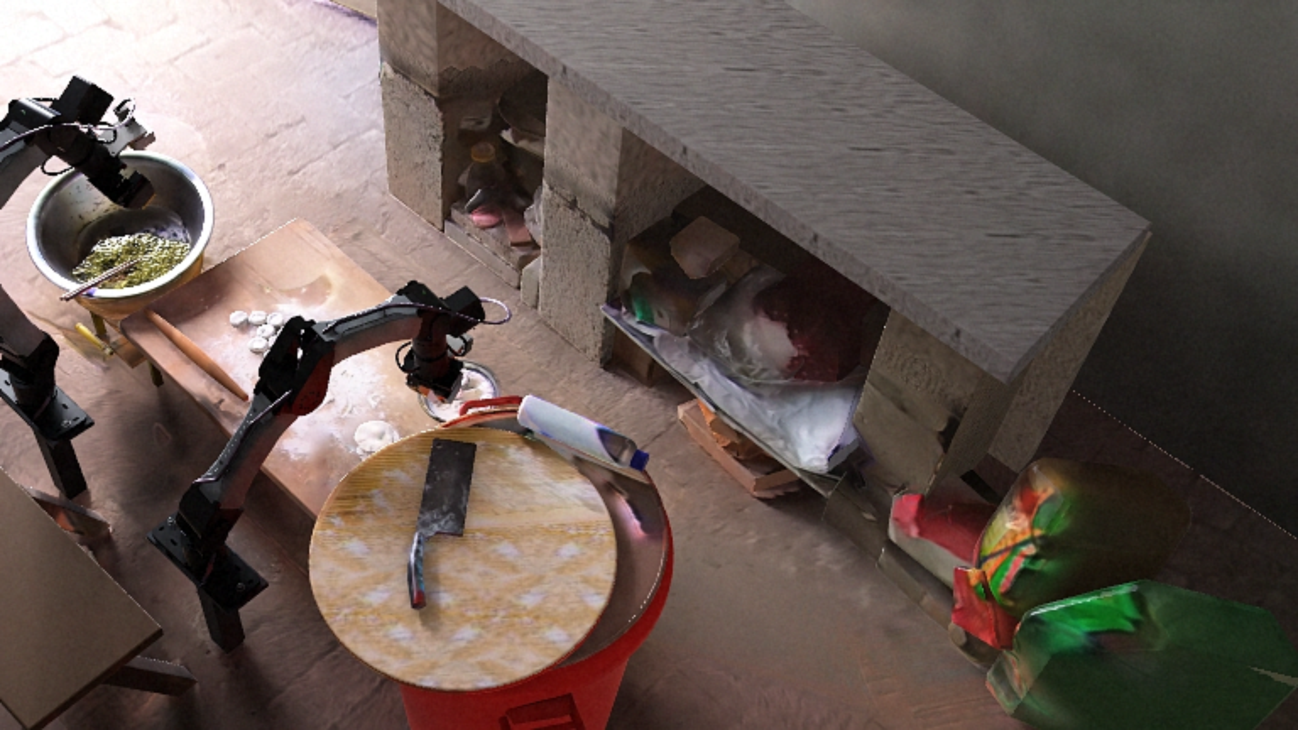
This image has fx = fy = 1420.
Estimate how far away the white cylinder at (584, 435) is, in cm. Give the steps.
True span ~ 19.5 cm
Edge pixels: (520, 407), (633, 456)
Span in the image = sqrt((633 - 520)**2 + (456 - 407)**2) = 123 px
Depth = focal length * true span / span in the image = 1420 * 19.5 / 123 = 225.1 cm
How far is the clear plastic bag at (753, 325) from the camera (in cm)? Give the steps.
True span ~ 21.3 cm
Edge pixels: (724, 290), (795, 375)
Span in the image = sqrt((795 - 724)**2 + (375 - 290)**2) = 111 px
Depth = focal length * true span / span in the image = 1420 * 21.3 / 111 = 272.5 cm
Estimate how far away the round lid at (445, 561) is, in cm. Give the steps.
True span ~ 44.7 cm
Edge pixels: (309, 561), (616, 561)
Span in the image = 616 - 309 = 307 px
Depth = focal length * true span / span in the image = 1420 * 44.7 / 307 = 206.8 cm
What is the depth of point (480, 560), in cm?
209.3
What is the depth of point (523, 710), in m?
2.000
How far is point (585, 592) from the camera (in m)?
2.077
